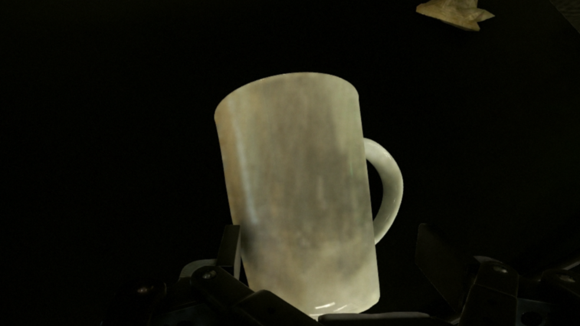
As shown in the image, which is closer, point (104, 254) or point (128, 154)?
point (104, 254)

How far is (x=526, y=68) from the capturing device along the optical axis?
28.6 cm

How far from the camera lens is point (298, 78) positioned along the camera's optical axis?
0.15 metres

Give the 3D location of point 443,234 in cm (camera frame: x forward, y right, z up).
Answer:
(14.5, 6.8, -3.2)

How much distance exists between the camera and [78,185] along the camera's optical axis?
0.661ft

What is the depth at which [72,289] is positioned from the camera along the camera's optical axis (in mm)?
178

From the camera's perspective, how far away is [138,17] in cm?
26.0

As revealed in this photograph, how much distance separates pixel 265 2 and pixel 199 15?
0.190ft

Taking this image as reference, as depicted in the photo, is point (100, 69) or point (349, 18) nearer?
point (100, 69)

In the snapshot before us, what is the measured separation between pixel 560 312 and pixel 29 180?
26.7 cm

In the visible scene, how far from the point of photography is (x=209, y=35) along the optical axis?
0.26m

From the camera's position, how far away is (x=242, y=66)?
25.2cm

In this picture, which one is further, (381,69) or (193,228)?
(381,69)

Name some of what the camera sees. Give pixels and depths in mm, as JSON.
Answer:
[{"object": "white cup", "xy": [299, 193], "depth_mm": 141}, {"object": "crumpled tan paper", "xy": [452, 9], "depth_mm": 298}]

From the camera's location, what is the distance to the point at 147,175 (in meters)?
0.21

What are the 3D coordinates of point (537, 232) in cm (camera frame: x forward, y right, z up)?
(22.4, 16.8, -4.7)

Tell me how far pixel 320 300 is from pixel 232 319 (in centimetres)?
5.5

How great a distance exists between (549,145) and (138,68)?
317 mm
